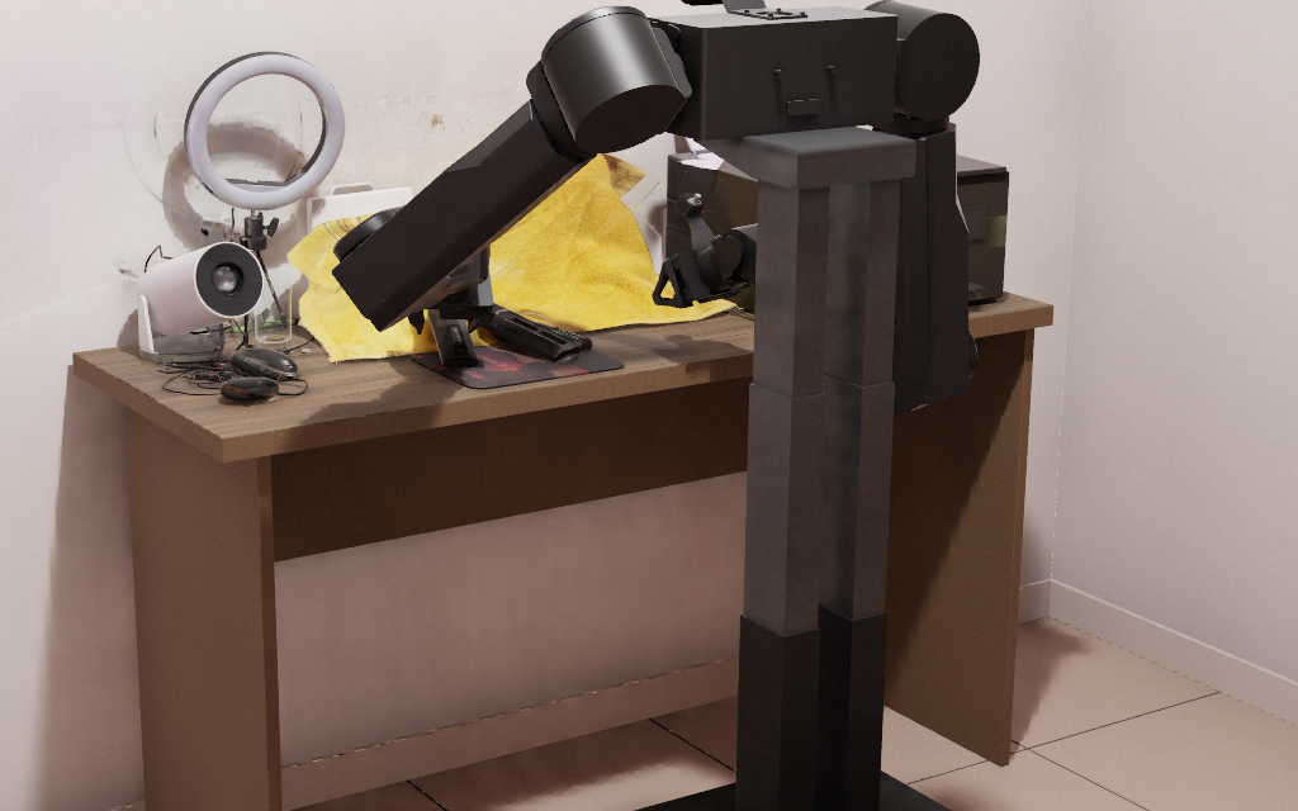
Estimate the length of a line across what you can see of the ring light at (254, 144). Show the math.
Actual size ≈ 21.6 cm
Endpoints: (219, 198), (309, 62)
Size in the image = sqrt((309 - 219)^2 + (198 - 62)^2) = 163 px
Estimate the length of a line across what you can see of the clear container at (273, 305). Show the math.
Actual size ≈ 10.3 cm
Endpoints: (272, 343), (274, 270)
Size in the image = sqrt((274 - 272)^2 + (343 - 270)^2) = 73 px
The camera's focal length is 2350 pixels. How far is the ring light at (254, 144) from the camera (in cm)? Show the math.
Distance = focal length * actual size / size in the image = 2350 * 21.6 / 163 = 311.4 cm
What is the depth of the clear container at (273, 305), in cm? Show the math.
Distance = focal length * actual size / size in the image = 2350 * 10.3 / 73 = 331.6 cm
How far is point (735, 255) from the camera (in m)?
2.949
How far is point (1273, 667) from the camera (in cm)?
385.5
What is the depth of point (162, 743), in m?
3.209
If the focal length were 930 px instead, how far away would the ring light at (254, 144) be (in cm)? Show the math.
Distance = focal length * actual size / size in the image = 930 * 21.6 / 163 = 123.2 cm
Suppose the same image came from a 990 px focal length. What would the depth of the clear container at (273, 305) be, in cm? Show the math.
Distance = focal length * actual size / size in the image = 990 * 10.3 / 73 = 139.7 cm
